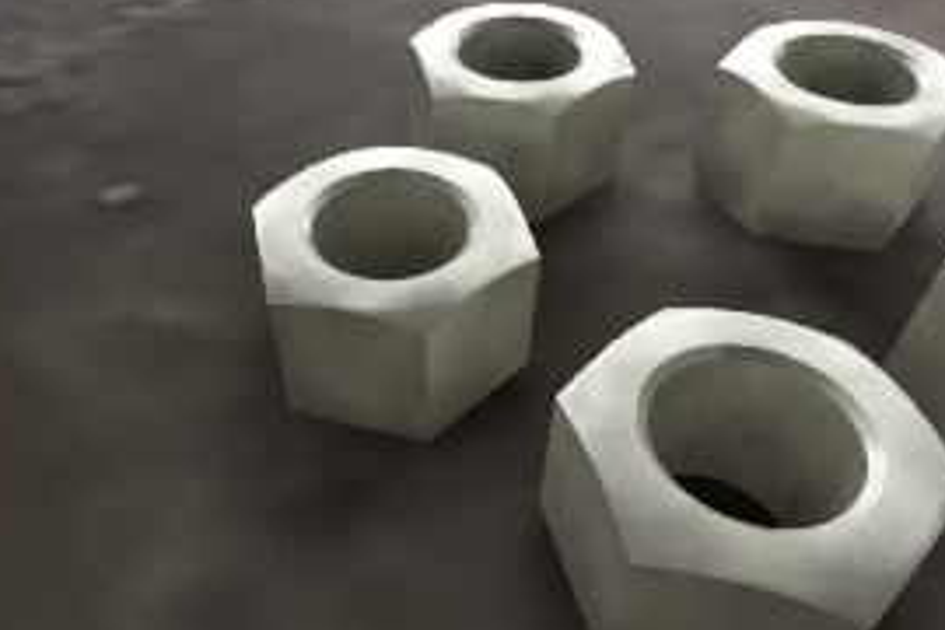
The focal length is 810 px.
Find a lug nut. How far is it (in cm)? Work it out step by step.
Pixel: (418, 246)
Edge pixels: (381, 147), (430, 440)
Span in pixels = √((430 - 381)² + (440 - 147)²) = 297 px
Actual span ≈ 2.4 cm
Depth = focal length × actual span / span in pixels = 810 × 2.4 / 297 = 6.5 cm
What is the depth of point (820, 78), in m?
0.081
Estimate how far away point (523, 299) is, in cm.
6.0
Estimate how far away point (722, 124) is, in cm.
7.8
